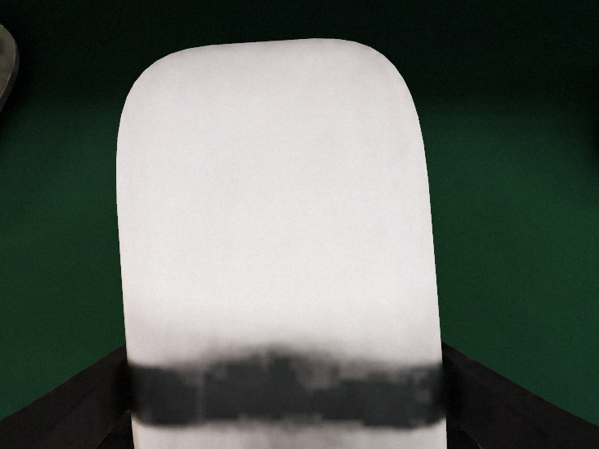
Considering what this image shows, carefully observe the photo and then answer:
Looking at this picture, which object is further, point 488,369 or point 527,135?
point 527,135

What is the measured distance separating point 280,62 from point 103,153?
118mm

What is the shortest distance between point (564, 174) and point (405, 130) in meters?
0.13

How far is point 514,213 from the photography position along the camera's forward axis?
16.9cm

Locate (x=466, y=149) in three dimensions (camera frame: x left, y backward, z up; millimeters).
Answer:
(-65, -170, 29)

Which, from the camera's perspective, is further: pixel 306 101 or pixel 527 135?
pixel 527 135

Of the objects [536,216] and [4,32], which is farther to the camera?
[536,216]

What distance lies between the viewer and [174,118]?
65 millimetres

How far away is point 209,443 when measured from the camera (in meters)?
0.06

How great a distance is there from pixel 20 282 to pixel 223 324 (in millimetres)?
131

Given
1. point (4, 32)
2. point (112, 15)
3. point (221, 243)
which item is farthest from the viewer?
point (112, 15)

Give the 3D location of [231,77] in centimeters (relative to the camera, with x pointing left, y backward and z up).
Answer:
(1.1, -6.6, 2.3)

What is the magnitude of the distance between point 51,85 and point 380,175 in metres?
0.15

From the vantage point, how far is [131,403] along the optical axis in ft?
0.23

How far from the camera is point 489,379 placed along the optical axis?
6.8 cm

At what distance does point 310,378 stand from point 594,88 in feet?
0.58

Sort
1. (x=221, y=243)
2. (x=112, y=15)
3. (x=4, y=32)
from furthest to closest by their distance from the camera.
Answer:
(x=112, y=15) > (x=4, y=32) > (x=221, y=243)

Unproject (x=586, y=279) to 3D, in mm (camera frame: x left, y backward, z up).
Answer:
(-110, -169, -21)

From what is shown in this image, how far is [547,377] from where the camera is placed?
6.53 inches

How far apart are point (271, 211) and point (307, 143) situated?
12 mm

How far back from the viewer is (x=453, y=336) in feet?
0.54

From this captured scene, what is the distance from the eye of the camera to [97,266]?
15.6cm

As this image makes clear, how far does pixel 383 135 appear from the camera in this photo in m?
0.07
